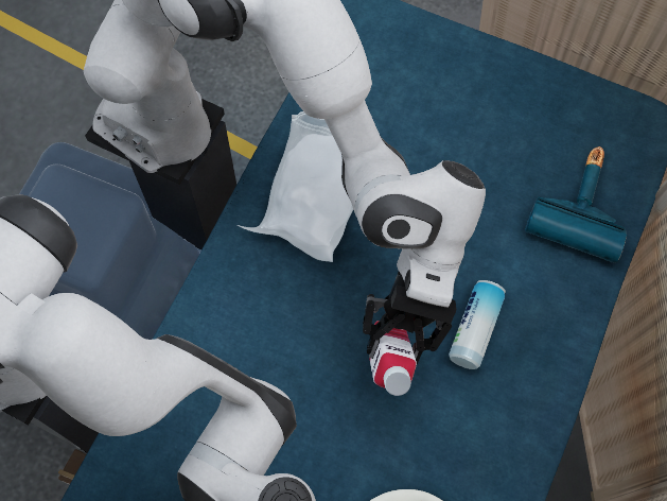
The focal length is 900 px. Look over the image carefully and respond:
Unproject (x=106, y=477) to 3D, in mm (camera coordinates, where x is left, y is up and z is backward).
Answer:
(372, -371, -1480)

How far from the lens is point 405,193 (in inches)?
48.38

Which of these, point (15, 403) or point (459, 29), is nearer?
point (15, 403)

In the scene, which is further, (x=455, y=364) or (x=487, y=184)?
(x=487, y=184)

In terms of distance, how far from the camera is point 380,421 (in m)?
1.52

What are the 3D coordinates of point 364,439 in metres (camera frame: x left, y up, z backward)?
(-0.051, -0.316, -1.509)

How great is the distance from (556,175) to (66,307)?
3.513ft

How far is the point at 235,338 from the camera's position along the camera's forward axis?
156.9cm

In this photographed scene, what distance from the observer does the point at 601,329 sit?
158.7 cm

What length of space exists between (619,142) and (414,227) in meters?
0.68

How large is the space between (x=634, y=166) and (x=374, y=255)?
0.53 m

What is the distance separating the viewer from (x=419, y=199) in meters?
1.23

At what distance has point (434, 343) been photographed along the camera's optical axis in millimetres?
1401

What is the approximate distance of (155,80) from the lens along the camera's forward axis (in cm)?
137.1

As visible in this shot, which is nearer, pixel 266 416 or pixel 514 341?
pixel 266 416

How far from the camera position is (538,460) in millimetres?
1502

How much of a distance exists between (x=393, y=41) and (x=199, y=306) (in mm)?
662

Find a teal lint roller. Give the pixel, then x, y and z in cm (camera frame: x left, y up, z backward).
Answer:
[559,218], at (-40.2, 5.8, -160.1)

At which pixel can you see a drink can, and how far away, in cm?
(472,348), 151.2 cm
